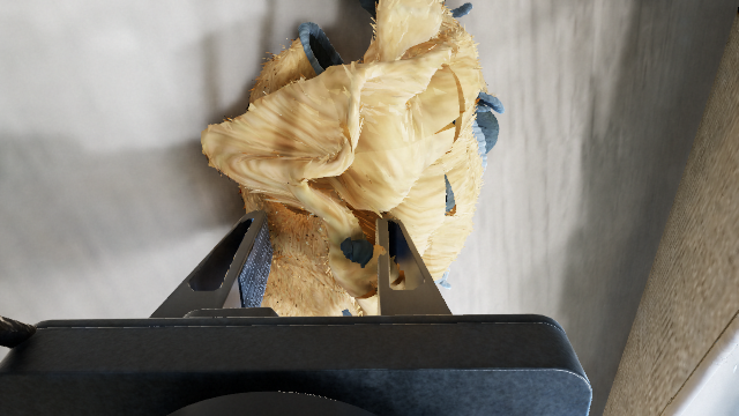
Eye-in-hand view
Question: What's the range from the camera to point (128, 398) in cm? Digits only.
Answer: 9.8

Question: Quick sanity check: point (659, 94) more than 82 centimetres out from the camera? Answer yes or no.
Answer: no

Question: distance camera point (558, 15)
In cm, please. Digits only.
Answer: 28.0

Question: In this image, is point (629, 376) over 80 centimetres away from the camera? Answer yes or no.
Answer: no

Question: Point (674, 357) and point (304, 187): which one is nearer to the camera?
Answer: point (304, 187)

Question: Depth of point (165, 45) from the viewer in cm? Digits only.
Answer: 15.9

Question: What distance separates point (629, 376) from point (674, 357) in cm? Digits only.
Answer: 9.3

